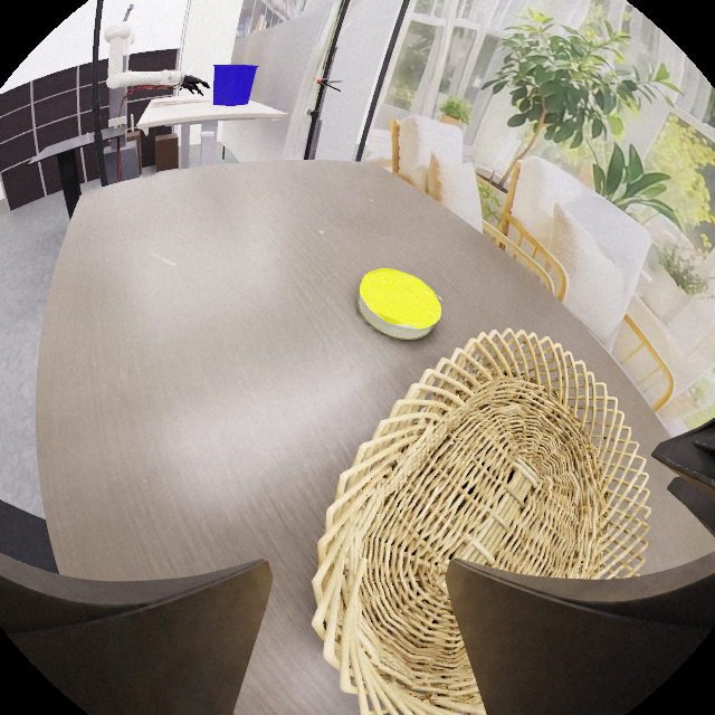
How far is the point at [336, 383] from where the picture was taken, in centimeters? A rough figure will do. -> It's 25 cm away.
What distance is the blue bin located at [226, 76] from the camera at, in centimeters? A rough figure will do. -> Around 101 cm.
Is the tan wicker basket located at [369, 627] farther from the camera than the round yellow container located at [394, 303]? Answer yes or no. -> no
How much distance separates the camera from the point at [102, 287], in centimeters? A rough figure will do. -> Roughly 25 cm.
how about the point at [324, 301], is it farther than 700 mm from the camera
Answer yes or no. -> no
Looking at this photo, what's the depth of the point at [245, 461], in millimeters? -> Estimated at 191 mm.
